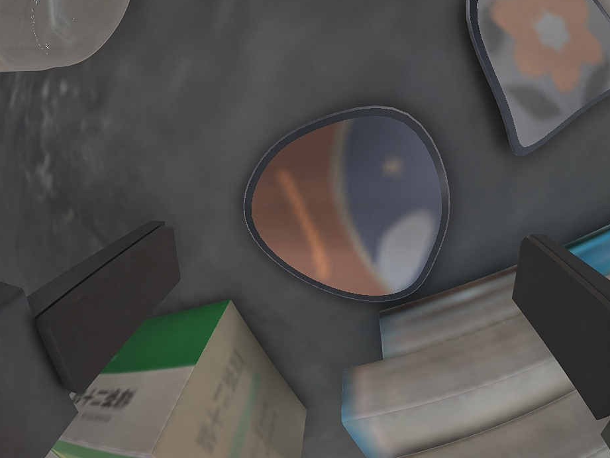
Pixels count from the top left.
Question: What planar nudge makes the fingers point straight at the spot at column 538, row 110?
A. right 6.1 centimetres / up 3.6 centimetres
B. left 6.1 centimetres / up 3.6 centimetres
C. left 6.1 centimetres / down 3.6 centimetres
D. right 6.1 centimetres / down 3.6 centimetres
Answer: A

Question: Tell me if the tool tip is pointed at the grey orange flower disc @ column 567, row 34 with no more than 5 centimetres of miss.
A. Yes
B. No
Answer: B

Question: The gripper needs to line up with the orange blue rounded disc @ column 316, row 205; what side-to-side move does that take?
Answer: Left 1.1 centimetres

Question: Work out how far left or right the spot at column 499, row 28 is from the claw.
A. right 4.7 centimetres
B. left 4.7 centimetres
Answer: A

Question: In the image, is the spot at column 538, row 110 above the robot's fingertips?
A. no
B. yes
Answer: B

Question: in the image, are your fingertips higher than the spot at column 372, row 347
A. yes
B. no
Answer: A

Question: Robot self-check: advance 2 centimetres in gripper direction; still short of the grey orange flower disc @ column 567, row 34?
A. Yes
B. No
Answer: A

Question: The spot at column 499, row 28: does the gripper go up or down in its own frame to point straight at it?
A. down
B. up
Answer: B

